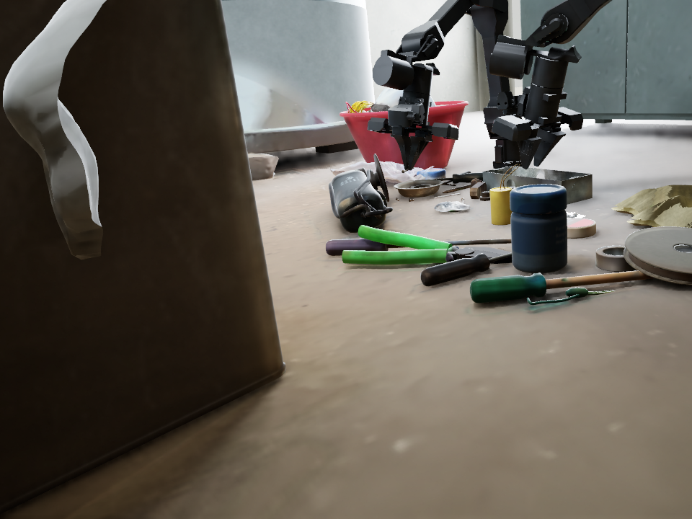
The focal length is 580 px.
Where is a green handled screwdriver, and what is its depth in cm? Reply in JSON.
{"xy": [537, 281], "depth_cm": 60.3}
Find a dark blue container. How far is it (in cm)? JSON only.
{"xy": [528, 238], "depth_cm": 67.1}
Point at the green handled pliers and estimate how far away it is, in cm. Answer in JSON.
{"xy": [429, 249], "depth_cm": 77.1}
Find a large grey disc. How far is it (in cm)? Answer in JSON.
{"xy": [663, 261], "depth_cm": 61.5}
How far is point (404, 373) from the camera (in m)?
0.478
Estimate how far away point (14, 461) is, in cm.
35.2
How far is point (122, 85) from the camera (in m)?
0.366
